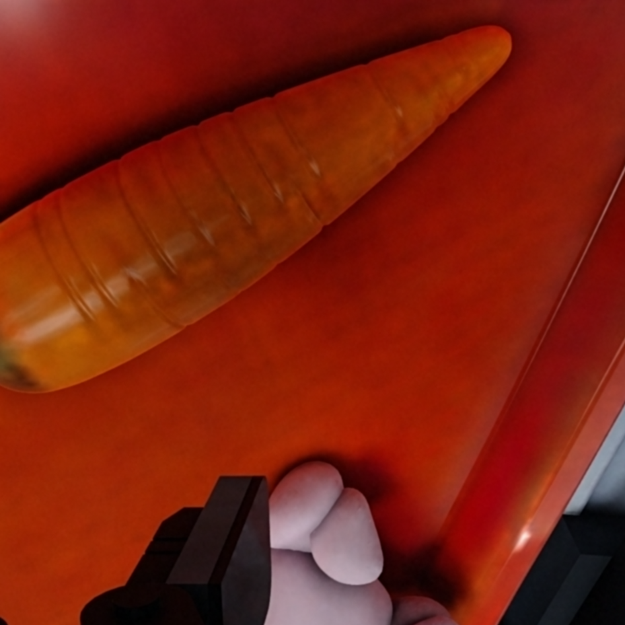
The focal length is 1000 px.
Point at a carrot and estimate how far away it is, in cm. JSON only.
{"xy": [134, 249], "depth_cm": 15.2}
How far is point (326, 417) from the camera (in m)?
0.218
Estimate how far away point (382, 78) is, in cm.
15.8
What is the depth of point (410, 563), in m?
0.253
